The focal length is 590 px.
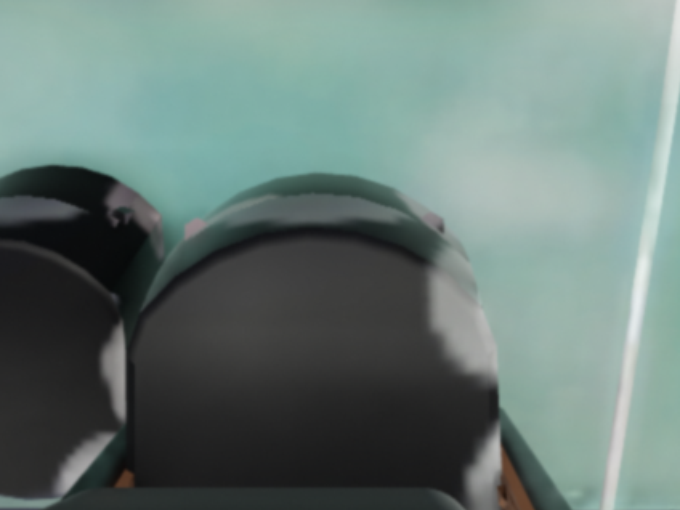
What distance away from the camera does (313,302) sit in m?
0.101

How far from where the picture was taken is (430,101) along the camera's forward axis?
17.3 centimetres

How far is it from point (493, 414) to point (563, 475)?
122 millimetres

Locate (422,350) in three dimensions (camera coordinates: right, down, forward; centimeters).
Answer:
(1.4, 1.6, 10.0)

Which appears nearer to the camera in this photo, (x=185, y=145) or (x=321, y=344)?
(x=321, y=344)

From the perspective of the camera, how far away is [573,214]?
0.592 feet

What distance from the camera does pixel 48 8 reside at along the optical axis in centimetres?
16.8

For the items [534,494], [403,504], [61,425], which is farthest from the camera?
[61,425]

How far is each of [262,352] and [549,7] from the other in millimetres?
131

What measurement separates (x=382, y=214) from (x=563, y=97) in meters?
0.090

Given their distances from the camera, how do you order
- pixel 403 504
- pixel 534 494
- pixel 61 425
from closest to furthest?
pixel 403 504 → pixel 534 494 → pixel 61 425

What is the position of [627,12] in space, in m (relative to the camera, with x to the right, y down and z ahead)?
(0.081, -0.068, 0.168)

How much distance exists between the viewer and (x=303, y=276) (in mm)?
101

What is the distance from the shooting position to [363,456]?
0.323 feet

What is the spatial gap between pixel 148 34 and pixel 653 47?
14.4cm

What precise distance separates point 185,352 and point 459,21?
123mm

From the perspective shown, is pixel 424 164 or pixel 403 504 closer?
pixel 403 504

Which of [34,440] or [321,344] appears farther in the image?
[34,440]

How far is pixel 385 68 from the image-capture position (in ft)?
0.562

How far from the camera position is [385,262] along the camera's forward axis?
0.331 ft

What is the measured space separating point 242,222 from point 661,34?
13.6cm

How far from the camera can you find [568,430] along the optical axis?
196mm

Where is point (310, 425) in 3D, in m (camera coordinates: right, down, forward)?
(-0.005, 0.029, 0.099)
